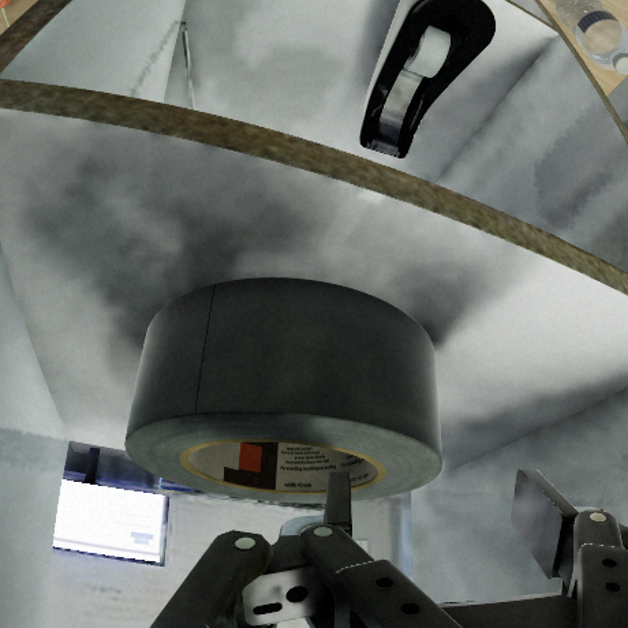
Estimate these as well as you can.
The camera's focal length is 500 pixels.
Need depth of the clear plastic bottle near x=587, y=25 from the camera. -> It's 47.5 cm away.
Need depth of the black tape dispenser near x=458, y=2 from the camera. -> It's 27.7 cm away.
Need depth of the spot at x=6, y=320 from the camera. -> It's 17.0 cm away.
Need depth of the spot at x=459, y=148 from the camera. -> It's 46.2 cm away.
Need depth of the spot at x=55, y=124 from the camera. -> It's 11.1 cm away.
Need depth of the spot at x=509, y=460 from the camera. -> It's 29.6 cm away.
